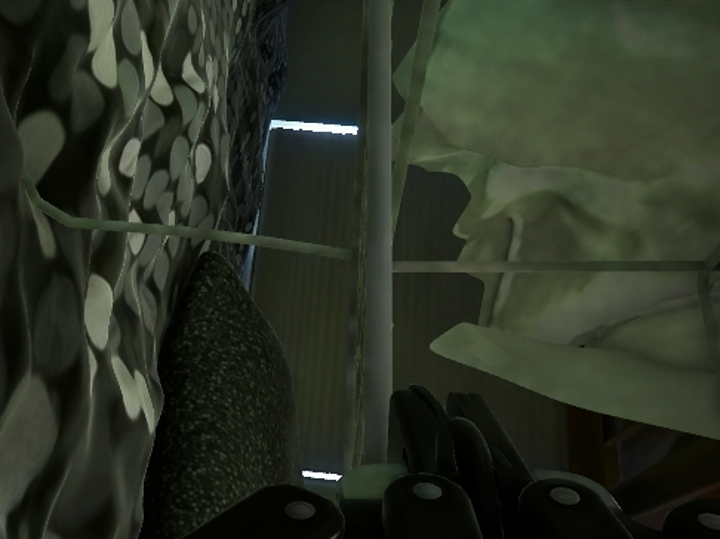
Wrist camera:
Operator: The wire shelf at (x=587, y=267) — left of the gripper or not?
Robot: nope
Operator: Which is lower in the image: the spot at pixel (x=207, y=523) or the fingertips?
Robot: the spot at pixel (x=207, y=523)
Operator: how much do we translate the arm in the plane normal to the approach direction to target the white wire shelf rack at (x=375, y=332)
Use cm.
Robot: 0.8 centimetres left, 1.3 centimetres up
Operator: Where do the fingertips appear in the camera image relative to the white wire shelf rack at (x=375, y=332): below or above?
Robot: below
